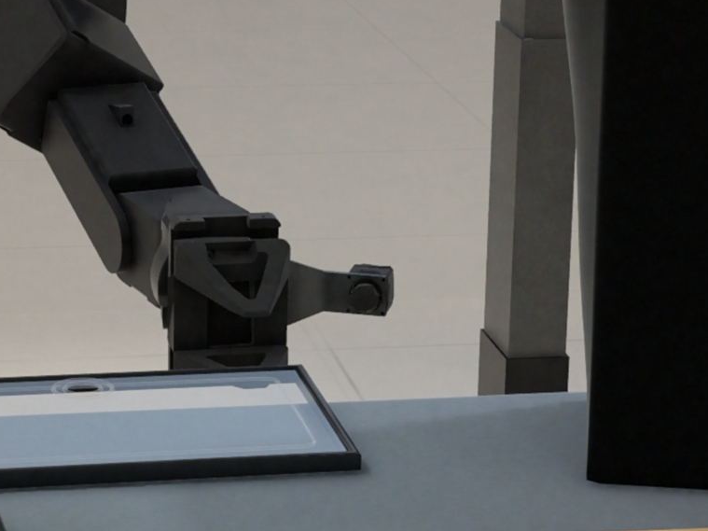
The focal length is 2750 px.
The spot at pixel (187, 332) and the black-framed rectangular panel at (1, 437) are 22 centimetres apart.
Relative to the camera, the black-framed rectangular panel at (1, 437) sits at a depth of 141 centimetres.
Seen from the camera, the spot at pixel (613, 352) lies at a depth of 137 centimetres.
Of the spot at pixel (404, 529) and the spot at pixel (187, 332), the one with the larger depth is the spot at pixel (187, 332).
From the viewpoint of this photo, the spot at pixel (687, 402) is 137 centimetres away.
